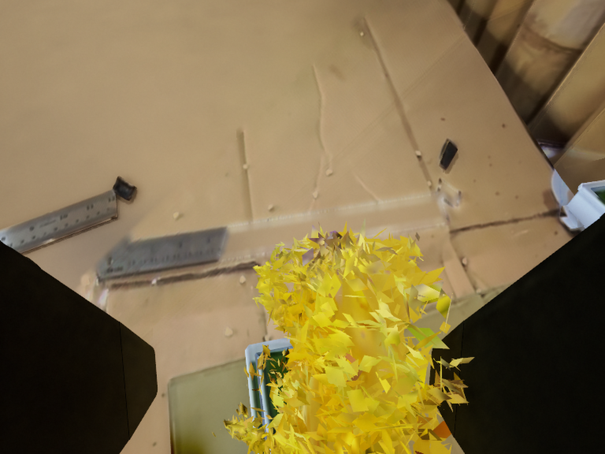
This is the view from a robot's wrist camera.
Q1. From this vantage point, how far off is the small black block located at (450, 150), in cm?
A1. Close to 37.6 centimeters.

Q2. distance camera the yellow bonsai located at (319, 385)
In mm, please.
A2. The camera is 70 millimeters from the yellow bonsai located at (319, 385).

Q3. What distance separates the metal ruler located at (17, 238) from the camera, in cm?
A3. 33.3 centimeters or so.

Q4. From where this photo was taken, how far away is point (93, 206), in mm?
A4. It's roughly 350 millimeters from the lens.

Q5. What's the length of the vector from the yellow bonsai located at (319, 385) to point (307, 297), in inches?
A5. That's roughly 1.4 inches.

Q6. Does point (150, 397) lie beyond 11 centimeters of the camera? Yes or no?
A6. no

